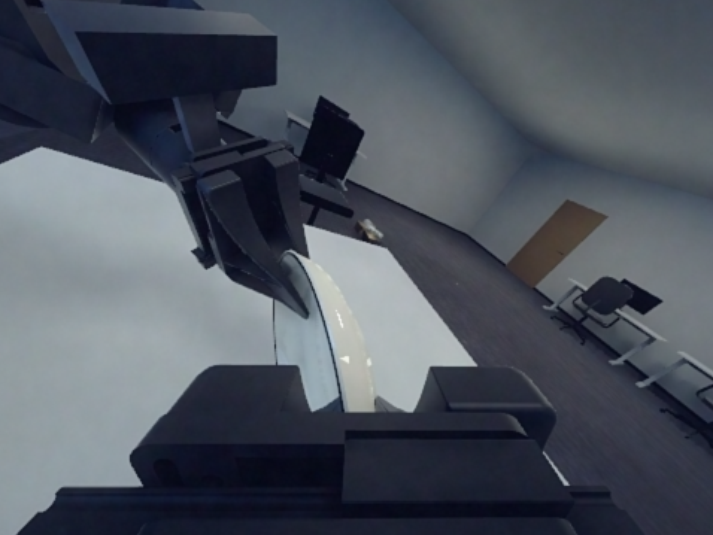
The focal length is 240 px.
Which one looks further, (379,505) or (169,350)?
(169,350)

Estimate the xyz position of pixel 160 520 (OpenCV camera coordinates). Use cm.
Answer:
(-2.2, 2.8, 2.6)

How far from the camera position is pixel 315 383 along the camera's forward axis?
0.208 m

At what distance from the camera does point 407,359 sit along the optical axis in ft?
1.414

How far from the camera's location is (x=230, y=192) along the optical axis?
14.2 centimetres

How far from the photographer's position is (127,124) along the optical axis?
0.614 ft

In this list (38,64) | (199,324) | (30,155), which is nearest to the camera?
(38,64)

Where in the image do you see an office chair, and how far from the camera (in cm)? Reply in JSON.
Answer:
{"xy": [315, 195], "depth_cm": 185.6}

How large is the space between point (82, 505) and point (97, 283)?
36.8cm

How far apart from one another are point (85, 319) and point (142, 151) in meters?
0.196

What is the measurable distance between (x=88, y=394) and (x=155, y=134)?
0.727ft

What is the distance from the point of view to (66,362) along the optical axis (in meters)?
0.219

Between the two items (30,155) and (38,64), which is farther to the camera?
(30,155)

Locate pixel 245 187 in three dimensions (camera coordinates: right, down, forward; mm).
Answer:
(-74, -53, 165)

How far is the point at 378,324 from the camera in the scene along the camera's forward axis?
477 millimetres

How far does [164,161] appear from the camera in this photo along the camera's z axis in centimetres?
17.8

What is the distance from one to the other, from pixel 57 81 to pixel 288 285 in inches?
6.89

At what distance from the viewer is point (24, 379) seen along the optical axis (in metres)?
0.199
